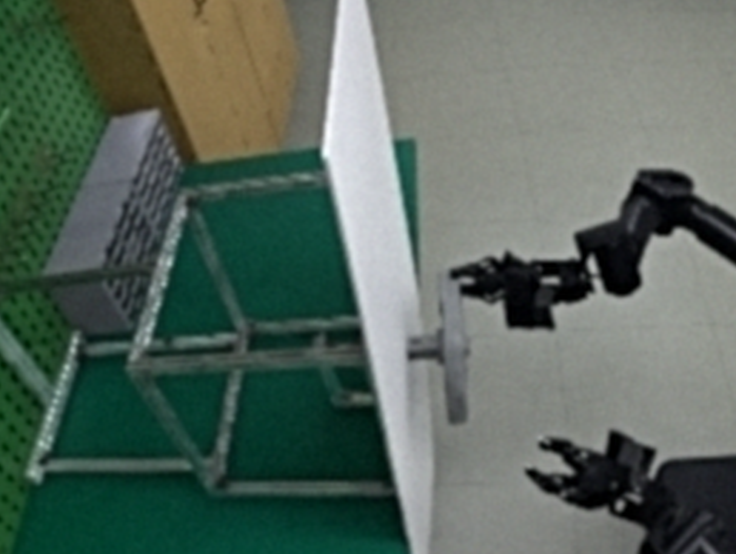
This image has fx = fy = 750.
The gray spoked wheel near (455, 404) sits one hundred twenty-nine centimetres from the camera.
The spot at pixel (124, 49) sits two hundred twelve centimetres from the camera.
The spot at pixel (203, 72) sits two hundred fifty-seven centimetres from the camera.
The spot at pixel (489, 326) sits two hundred seventy-two centimetres from the camera.
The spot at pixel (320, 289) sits one hundred eighty centimetres from the camera.
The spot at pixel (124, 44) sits two hundred eleven centimetres from the camera.
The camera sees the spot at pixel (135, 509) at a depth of one hundred forty-five centimetres.
